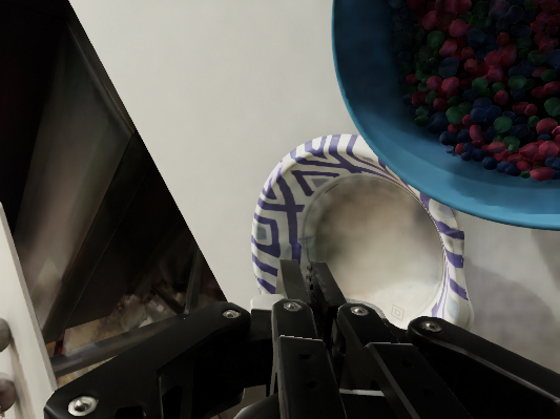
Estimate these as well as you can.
[request] Should the gripper go up or down in the onboard camera view so it's aimed squarely at point (378, 2)?
[reply] up
[request] Should the gripper go up or down in the onboard camera view so it's aimed squarely at point (548, 149)?
[reply] up
[request] Should the gripper go up or down in the onboard camera view so it's aimed squarely at point (548, 9)?
[reply] up
[request] Estimate how much forward motion is left before the fingertips come level with point (548, 149). [centimeters]
[reply] 1.4
[request] From the wrist camera, does point (548, 149) show up left or right of the gripper?
[reply] right
[request] Left or right: where is point (548, 9) relative to the jaws?
[reply] right
[request] Lateral shift needed to align the end effector with point (378, 2)? [centimeters] Use signs: + is right.
[reply] +4.3
[request] if the hand moves 1.4cm straight ahead, does it still fall short of point (548, 9)
[reply] yes
